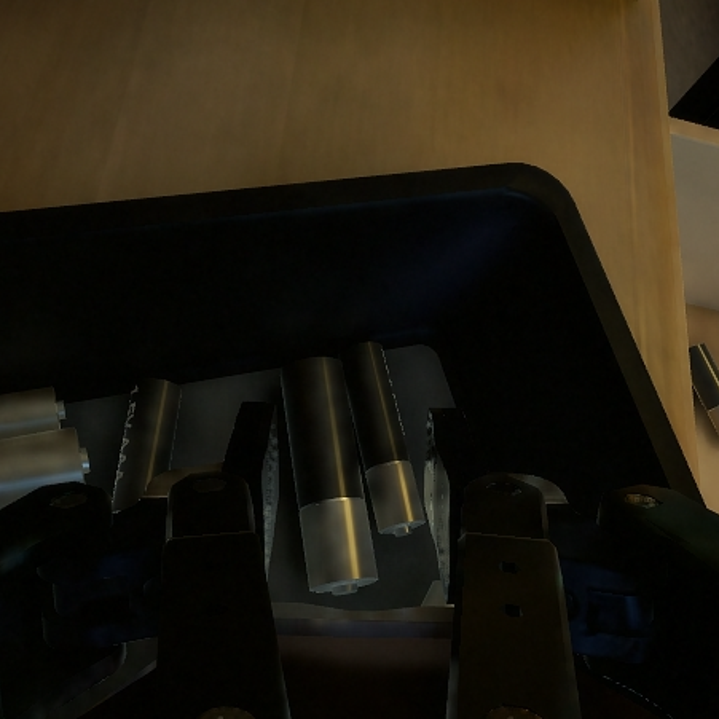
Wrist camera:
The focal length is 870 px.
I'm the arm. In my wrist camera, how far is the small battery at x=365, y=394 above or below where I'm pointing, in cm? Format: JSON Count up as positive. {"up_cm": 0.5}
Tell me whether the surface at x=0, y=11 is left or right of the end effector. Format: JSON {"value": "left"}
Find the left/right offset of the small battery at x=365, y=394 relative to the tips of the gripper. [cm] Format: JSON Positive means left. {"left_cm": -0.3}
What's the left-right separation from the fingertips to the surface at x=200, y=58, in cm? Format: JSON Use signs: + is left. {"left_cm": 4.0}
